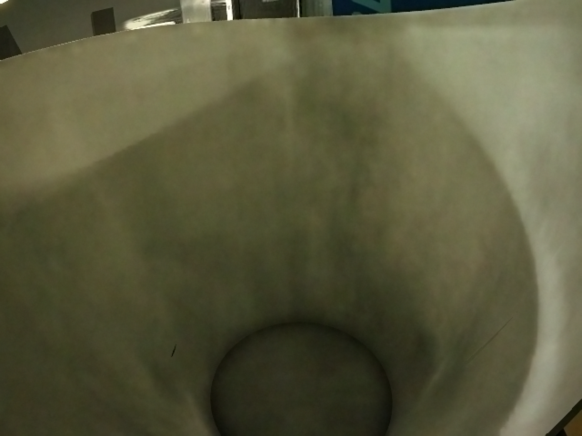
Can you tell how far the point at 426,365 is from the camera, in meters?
From the lens, the point at 426,365 is about 0.052 meters away.
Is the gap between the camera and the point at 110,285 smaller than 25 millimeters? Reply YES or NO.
NO
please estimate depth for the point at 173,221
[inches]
Relative to the camera, the point at 173,221 sits at a depth of 2.5 inches.
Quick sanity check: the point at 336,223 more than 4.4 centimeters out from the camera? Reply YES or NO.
YES
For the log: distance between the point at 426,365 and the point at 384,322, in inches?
A straight line from the point at 426,365 to the point at 384,322 would be 0.9 inches long.
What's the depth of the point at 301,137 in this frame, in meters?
The camera sees the point at 301,137 at a depth of 0.071 meters.
